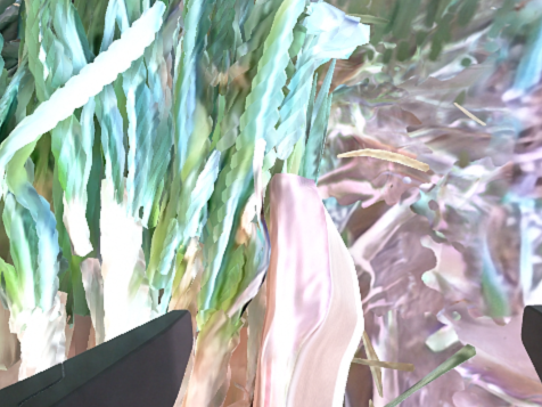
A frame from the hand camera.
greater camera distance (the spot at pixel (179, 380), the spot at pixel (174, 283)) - The spot at pixel (174, 283).
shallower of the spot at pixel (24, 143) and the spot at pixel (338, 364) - The spot at pixel (24, 143).
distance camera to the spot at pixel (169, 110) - 29 centimeters.
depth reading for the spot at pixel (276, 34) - 25 centimeters.
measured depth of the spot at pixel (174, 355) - 10 centimeters.
